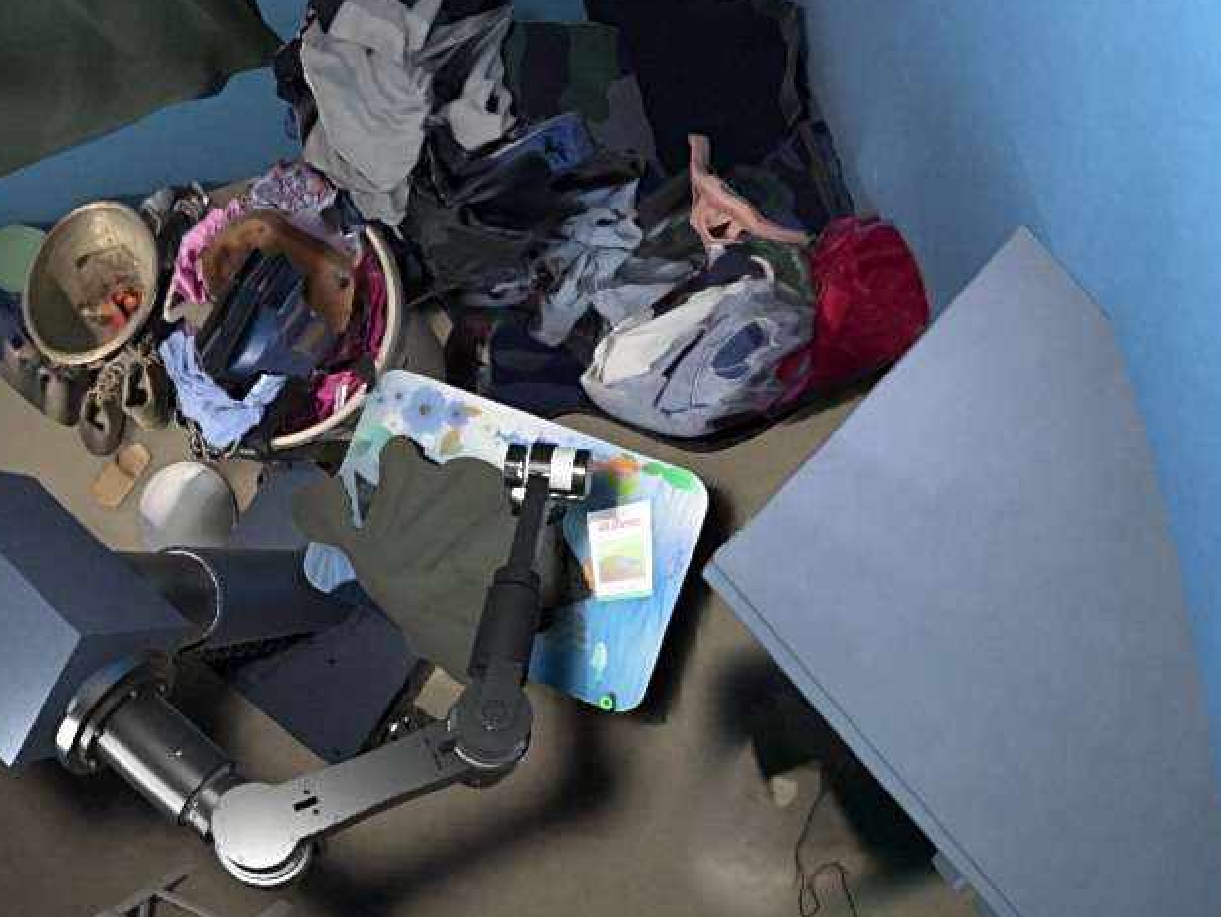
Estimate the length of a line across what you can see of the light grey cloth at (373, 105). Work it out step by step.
Actual size ≈ 17.7 cm
Edges: (318, 108), (432, 103)
Size in pixels = √((432 − 318)² + (108 − 103)²) = 114 px
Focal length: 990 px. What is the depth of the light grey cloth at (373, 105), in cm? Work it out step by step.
Distance = focal length × actual size / size in pixels = 990 × 17.7 / 114 = 153.7 cm
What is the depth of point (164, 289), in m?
2.279
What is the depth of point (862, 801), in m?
1.897
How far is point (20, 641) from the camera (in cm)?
85.2
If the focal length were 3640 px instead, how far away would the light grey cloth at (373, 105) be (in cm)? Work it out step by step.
Distance = focal length × actual size / size in pixels = 3640 × 17.7 / 114 = 565.2 cm
